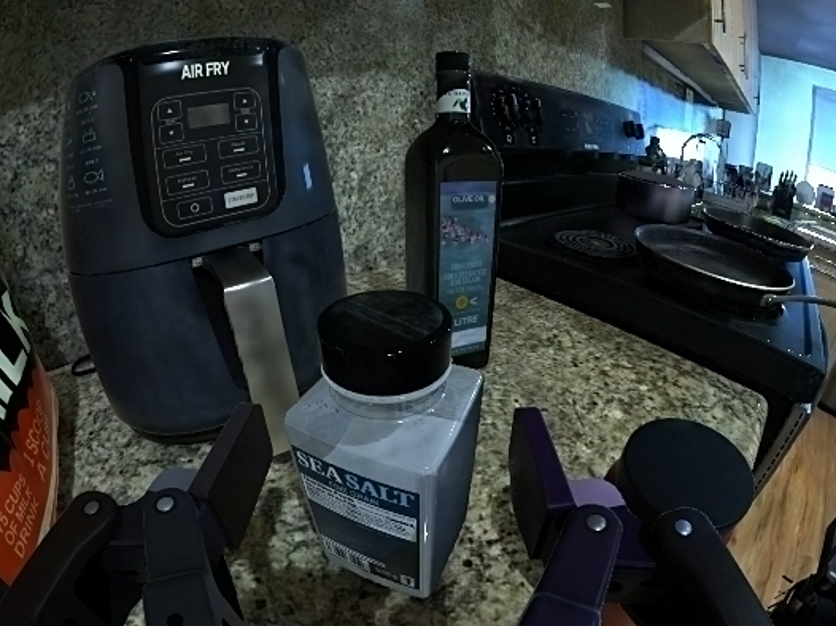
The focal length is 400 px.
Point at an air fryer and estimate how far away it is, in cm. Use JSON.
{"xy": [212, 173], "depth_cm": 22.1}
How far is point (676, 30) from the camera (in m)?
0.782
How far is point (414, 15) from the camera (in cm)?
52.7
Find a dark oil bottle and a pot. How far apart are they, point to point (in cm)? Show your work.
Dark oil bottle: pixel (441, 159), depth ≈ 30.0 cm
Pot: pixel (634, 204), depth ≈ 83.8 cm
Offset in the image plane ≈ 52.3 cm
Depth offset = 83.8 - 30.0 = 53.8 cm
Distance = √(offset in the image plane² + depth offset²) = √(52.3² + 53.8²) = 75.0 cm
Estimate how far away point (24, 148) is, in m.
0.272
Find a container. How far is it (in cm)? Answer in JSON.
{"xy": [361, 423], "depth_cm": 15.1}
